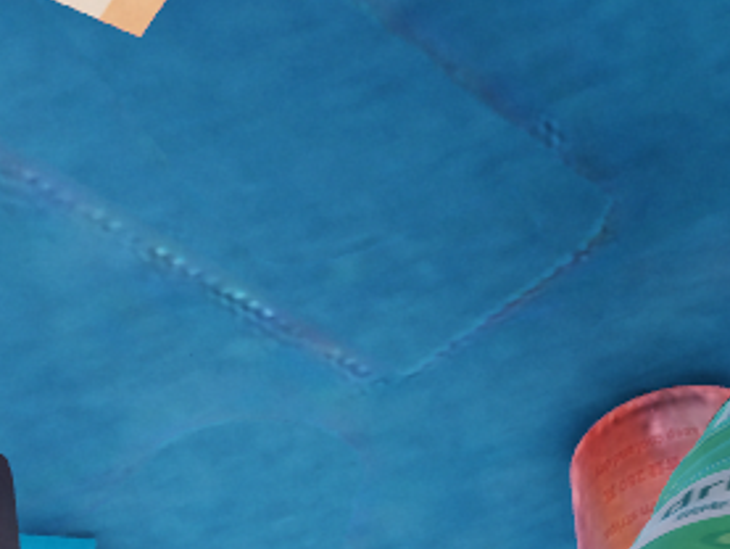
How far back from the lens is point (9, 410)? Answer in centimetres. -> 60.6 cm
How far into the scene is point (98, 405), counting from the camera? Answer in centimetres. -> 60.9 cm
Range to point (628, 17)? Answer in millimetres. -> 502 mm
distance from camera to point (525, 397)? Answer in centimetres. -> 63.1 cm
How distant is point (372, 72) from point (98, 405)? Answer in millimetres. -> 176 mm
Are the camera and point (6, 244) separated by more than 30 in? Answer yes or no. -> no
